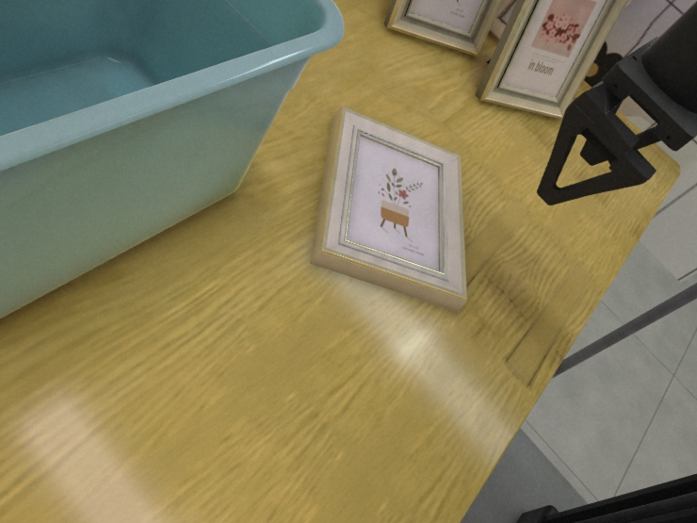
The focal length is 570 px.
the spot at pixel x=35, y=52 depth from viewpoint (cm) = 45.2
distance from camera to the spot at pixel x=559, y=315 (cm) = 57.7
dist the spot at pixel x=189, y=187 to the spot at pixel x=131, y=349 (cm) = 11.9
